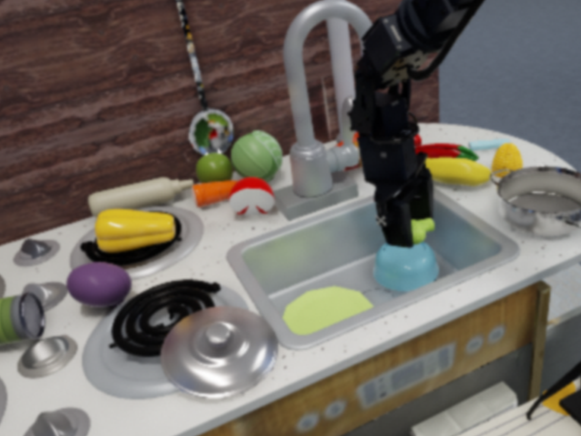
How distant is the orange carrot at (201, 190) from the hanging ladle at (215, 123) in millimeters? 104 mm
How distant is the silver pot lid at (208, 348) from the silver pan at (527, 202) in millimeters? 381 mm
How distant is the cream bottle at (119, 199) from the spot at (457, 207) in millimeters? 407 mm
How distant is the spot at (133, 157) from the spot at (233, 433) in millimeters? 408 mm
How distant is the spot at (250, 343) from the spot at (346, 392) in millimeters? 98 mm
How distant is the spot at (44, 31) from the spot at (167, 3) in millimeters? 136 mm
